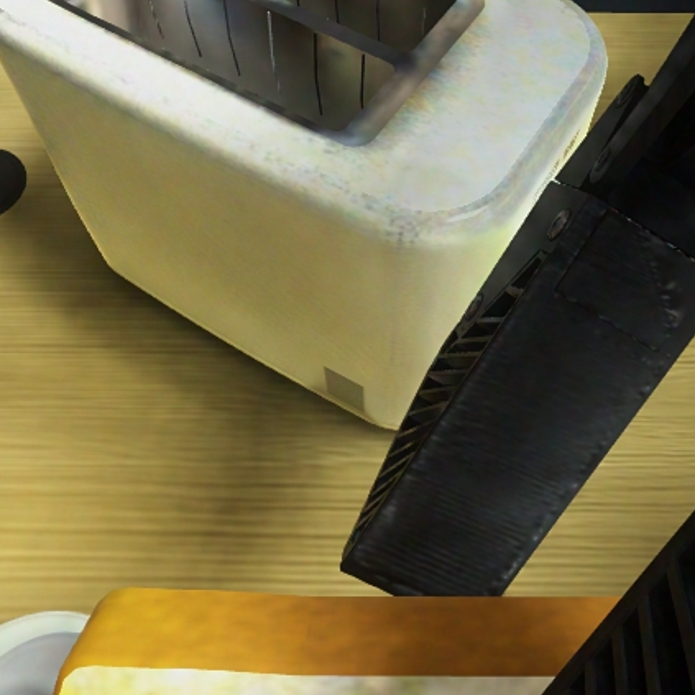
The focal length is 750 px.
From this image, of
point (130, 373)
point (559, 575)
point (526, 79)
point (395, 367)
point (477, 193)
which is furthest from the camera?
point (130, 373)

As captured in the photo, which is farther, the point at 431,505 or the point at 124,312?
the point at 124,312

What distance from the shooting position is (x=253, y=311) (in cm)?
32.9

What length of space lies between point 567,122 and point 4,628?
27.0 centimetres

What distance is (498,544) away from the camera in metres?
0.119

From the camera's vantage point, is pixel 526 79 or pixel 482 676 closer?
pixel 482 676

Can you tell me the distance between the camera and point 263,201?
0.252 m

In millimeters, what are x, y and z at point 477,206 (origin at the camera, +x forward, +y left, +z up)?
(229, -40, 43)

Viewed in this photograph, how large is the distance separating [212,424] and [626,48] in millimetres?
366

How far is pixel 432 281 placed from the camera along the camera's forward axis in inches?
9.73

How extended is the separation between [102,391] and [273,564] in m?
0.127

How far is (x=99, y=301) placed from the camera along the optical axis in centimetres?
41.2

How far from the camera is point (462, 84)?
0.253 meters

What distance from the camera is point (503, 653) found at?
0.292ft

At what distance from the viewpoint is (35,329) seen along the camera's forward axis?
404 millimetres

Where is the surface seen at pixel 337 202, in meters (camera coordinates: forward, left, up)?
(0.233, 0.003, 0.045)

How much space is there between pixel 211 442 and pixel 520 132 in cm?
21.3
